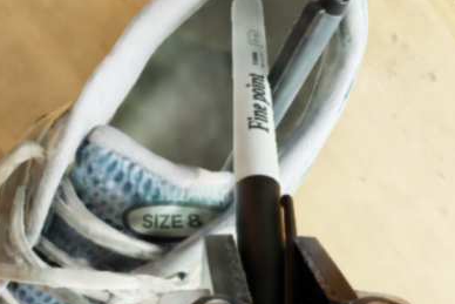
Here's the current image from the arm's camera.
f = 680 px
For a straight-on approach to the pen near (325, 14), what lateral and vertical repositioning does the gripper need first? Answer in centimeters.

Move 2.1 cm to the right and 5.9 cm up to align with the pen near (325, 14).

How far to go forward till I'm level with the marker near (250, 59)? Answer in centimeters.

5.5 cm from the fingertips.

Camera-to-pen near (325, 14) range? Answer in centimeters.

About 18.1 cm.

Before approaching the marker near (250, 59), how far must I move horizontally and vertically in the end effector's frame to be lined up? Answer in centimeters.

The alignment correction needed for the marker near (250, 59) in gripper coordinates is 0.5 cm to the right and 4.5 cm up.

